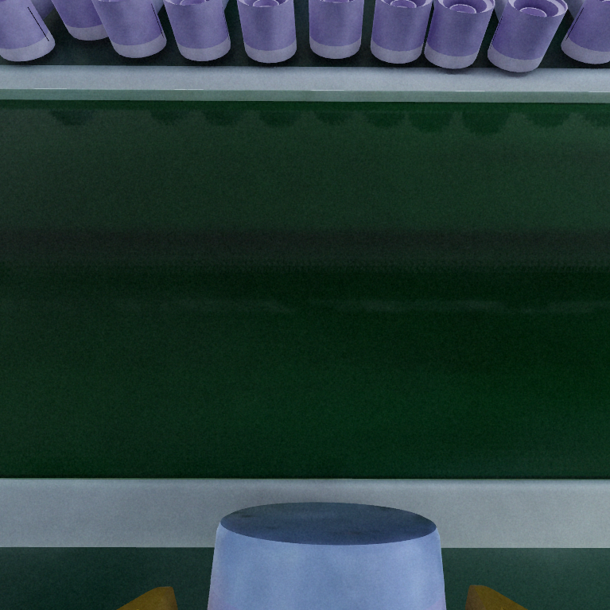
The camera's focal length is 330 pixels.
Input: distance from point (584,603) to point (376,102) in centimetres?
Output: about 48.7 cm
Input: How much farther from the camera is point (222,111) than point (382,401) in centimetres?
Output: about 14.8 cm
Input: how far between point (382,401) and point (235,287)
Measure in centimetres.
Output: about 16.3 cm
